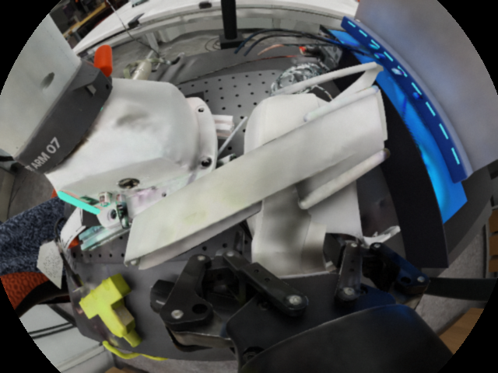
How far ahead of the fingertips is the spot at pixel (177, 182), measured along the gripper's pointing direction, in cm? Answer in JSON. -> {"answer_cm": 2.8}
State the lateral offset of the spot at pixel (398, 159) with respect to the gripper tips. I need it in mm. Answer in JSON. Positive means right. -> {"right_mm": 188}
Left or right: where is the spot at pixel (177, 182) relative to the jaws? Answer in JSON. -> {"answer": "left"}
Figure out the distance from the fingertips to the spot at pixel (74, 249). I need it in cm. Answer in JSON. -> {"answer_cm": 34.4}
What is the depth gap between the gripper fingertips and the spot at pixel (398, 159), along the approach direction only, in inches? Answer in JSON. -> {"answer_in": 2.0}
